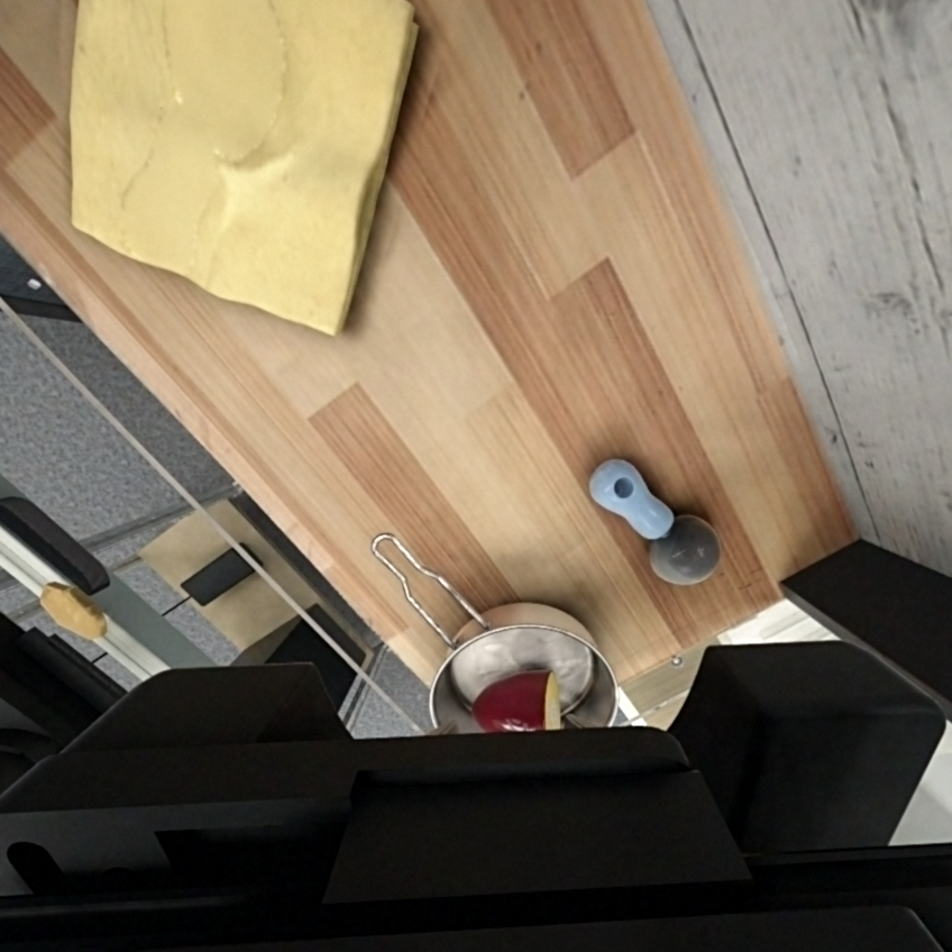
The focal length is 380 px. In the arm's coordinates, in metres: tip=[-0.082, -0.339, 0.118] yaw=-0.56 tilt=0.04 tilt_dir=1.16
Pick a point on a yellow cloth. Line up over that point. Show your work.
Yellow cloth: at (185, 71)
Going straight down, the gripper lands at: (508, 613)
Offset right in the picture ≈ -0.107 m
Offset up in the picture ≈ 0.228 m
Picture right, in the arm's axes = (cos(yaw), sin(yaw)) = (cos(-0.56), sin(-0.56)) = (0.847, -0.531)
Picture up, in the arm's axes = (-sin(yaw), cos(yaw)) = (0.531, 0.847)
Move = offset right × picture right + offset up × picture up = -0.107 × (0.847, -0.531) + 0.228 × (0.531, 0.847) = (0.030, 0.250) m
Target = tip + move = (-0.082, -0.339) + (0.030, 0.250) = (-0.052, -0.089) m
Distance to move = √(0.030² + 0.250²) = 0.252 m
Lined up before the move (within 0.02 m)? 0.252 ≥ 0.02, so no
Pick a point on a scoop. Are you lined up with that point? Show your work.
Scoop: at (618, 483)
Going straight down, the gripper lands at: (508, 613)
Offset right in the picture ≈ 0.055 m
Offset up in the picture ≈ 0.074 m
Picture right, in the arm's axes = (cos(yaw), sin(yaw)) = (cos(-0.56), sin(-0.56)) = (0.847, -0.531)
Picture up, in the arm's axes = (-sin(yaw), cos(yaw)) = (0.531, 0.847)
Move = offset right × picture right + offset up × picture up = 0.055 × (0.847, -0.531) + 0.074 × (0.531, 0.847) = (0.086, 0.033) m
Target = tip + move = (-0.082, -0.339) + (0.086, 0.033) = (0.004, -0.306) m
Distance to move = √(0.086² + 0.033²) = 0.092 m
Lined up (within 0.02 m)? 0.092 ≥ 0.02, so no
